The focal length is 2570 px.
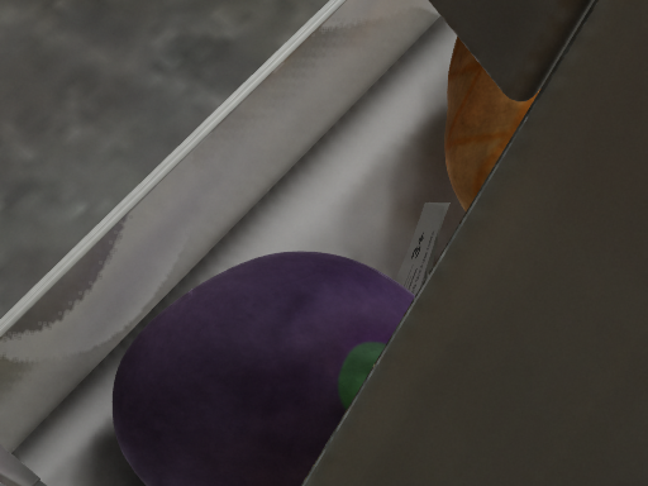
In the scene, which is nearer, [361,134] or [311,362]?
[311,362]

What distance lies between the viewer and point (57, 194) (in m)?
1.773

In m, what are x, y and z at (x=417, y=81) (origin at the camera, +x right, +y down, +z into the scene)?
(0.026, -0.045, 0.723)

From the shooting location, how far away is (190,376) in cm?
58.1

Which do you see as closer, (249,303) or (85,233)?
(249,303)

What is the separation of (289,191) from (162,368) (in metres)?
0.113

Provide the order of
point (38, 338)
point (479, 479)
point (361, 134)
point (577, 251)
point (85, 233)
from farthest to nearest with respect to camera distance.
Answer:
point (85, 233) → point (361, 134) → point (38, 338) → point (479, 479) → point (577, 251)

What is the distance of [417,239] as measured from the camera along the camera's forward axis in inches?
25.62

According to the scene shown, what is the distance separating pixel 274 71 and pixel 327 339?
6.3 cm

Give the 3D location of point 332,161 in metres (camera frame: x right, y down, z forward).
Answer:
(0.002, -0.022, 0.697)

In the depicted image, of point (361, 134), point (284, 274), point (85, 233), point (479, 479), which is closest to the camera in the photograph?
point (479, 479)

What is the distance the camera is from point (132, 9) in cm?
189.2

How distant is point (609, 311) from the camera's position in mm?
280

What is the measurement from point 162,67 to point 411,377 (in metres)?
1.573

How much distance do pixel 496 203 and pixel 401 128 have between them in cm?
43.1

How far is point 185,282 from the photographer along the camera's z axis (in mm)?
659

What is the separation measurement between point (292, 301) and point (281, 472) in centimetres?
3.9

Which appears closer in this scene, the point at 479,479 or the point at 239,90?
the point at 479,479

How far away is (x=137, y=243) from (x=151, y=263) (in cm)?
2.9

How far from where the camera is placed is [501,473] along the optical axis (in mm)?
306

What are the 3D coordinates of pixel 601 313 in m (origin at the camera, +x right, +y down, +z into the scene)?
(0.030, 0.008, 0.280)

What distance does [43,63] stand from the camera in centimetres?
183.8

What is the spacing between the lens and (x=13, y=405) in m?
0.581
